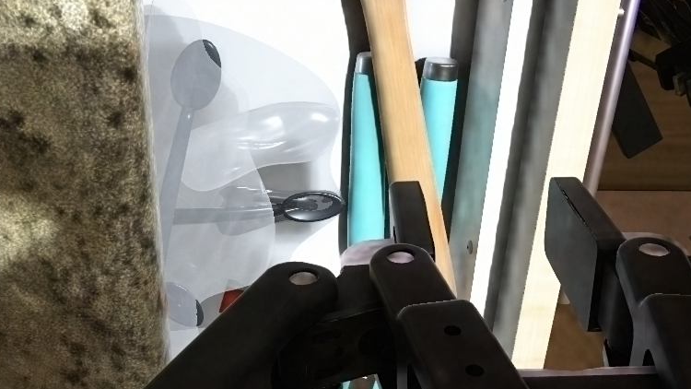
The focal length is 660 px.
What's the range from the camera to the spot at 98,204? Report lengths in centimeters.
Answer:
24.3 cm
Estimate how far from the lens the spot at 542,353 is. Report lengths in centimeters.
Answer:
34.5 cm
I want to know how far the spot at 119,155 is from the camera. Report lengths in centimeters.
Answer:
23.8 cm
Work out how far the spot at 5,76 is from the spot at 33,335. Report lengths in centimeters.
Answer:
10.6 cm
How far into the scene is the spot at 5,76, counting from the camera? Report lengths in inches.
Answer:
8.7 in
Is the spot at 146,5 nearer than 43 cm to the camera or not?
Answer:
yes
